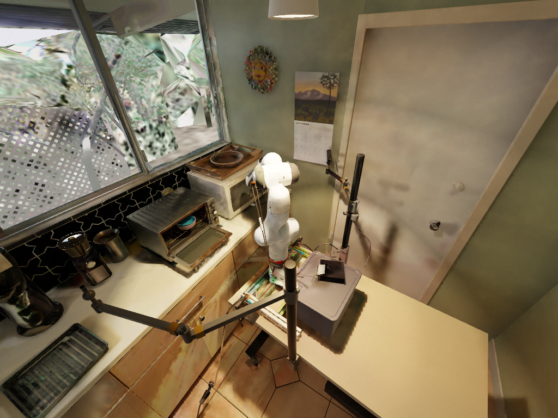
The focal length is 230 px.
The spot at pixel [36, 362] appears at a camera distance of 3.1 feet.
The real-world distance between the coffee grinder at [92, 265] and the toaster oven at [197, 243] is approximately 1.7 feet.
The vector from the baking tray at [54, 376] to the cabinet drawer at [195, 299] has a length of 2.0 feet.
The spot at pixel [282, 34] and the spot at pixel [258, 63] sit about 0.8 feet from each other.
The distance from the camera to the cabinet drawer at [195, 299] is 4.3 feet.
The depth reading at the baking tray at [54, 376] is 3.0 feet.
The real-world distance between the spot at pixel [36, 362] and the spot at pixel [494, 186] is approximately 7.7 feet.
